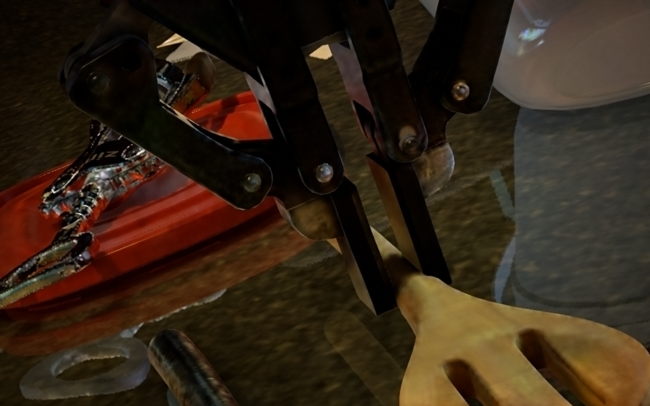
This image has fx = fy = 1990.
| viewer distance to the surface at column 290, row 136 | 0.51 m. |
| farther-by the surface at column 467, row 89 vs the surface at column 628, row 379 | 0.09 m. |
| the surface at column 376, row 239 → the surface at column 120, row 262 length | 0.20 m. |
